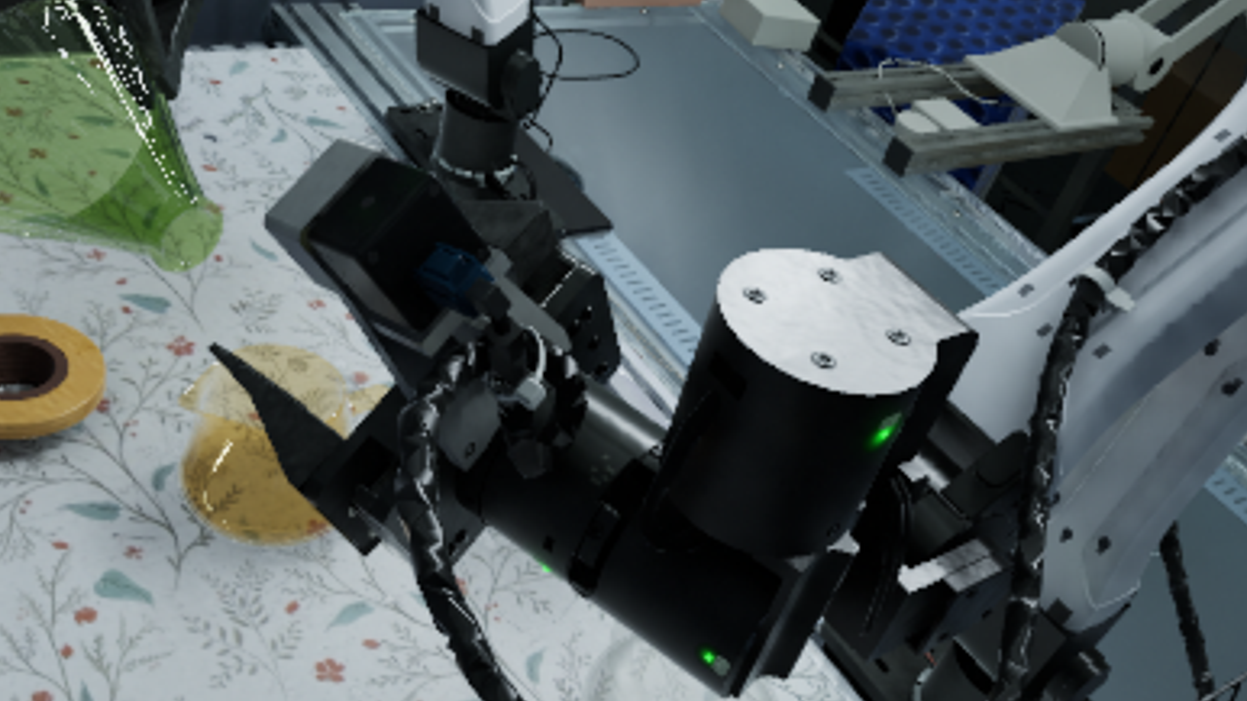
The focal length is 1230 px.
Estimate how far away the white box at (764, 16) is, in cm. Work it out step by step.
Real span ≈ 10.8 cm
Endpoints: (724, 3), (813, 33)
Span in the image = √((813 - 724)² + (33 - 3)²) = 94 px
Depth = focal length · real span / span in the image = 1230 · 10.8 / 94 = 141.3 cm
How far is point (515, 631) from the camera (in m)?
0.714
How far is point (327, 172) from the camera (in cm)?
30.9
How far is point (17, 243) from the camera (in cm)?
83.5
